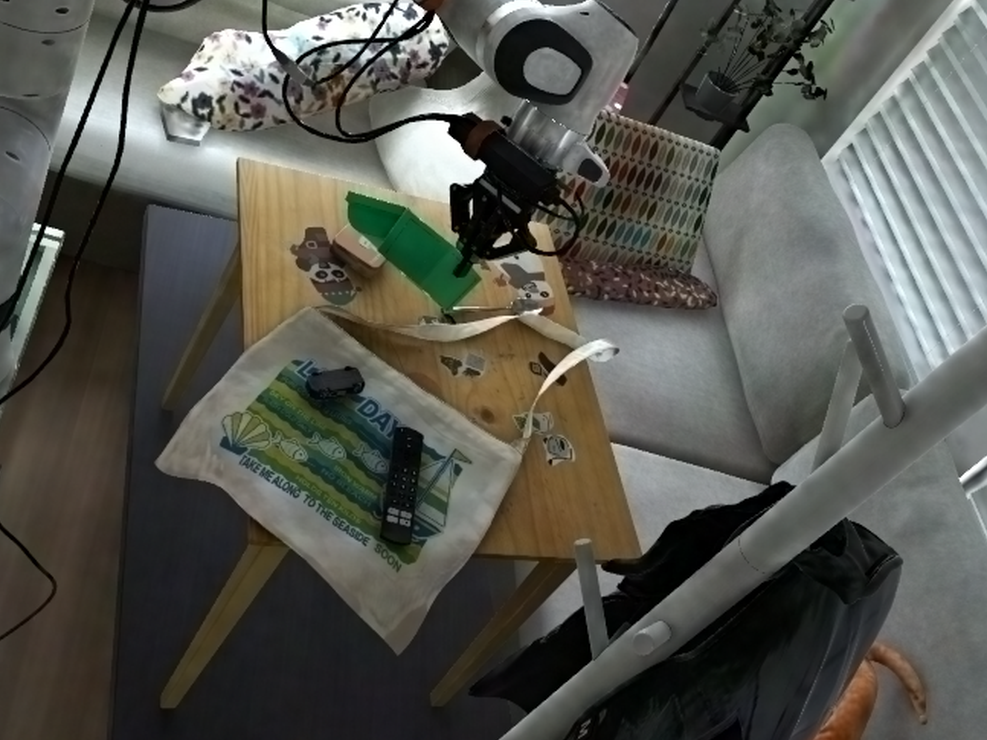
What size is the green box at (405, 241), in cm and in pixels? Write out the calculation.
True size ≈ 19.5 cm
Opposite edges: (347, 193), (468, 293)
Size in pixels = √((468 − 347)² + (293 − 193)²) = 157 px
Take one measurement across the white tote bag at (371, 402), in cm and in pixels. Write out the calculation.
True size ≈ 34.4 cm
Opposite edges: (272, 331), (503, 496)
Size in pixels = √((503 − 272)² + (496 − 331)²) = 284 px
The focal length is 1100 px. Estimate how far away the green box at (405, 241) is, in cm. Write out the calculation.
Depth = focal length × true size ÷ size in pixels = 1100 × 19.5 ÷ 157 = 136.6 cm
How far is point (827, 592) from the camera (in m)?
0.83
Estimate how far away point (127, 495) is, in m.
1.70
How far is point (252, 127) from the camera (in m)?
2.36
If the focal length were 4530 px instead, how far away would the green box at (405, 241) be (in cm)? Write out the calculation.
Depth = focal length × true size ÷ size in pixels = 4530 × 19.5 ÷ 157 = 562.6 cm
